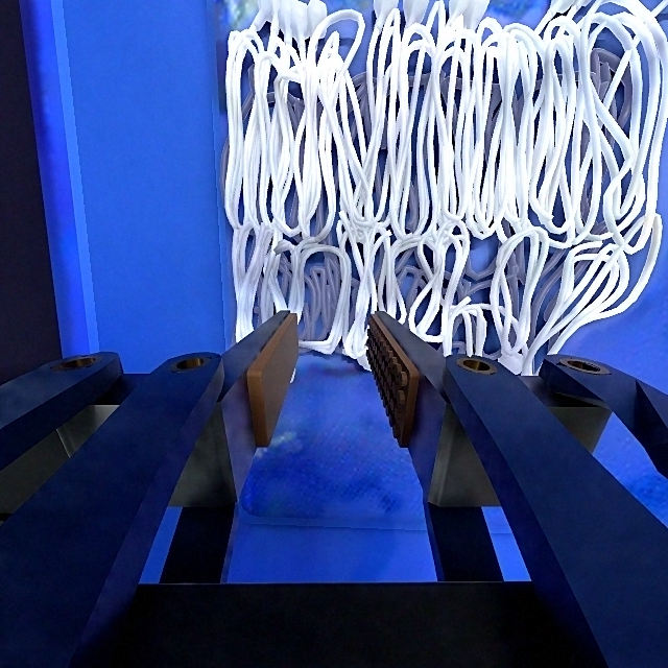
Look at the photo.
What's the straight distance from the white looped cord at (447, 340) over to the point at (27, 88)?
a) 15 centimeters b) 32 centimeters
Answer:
b) 32 centimeters
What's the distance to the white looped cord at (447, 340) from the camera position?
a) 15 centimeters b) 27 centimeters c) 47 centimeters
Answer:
a) 15 centimeters
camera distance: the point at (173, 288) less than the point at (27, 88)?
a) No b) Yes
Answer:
b) Yes
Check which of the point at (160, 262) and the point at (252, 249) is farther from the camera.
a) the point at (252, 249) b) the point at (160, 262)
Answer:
a) the point at (252, 249)
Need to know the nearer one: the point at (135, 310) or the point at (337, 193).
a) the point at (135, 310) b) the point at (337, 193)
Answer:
a) the point at (135, 310)
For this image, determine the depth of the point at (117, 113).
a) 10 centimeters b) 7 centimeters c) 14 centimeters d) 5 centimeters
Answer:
a) 10 centimeters
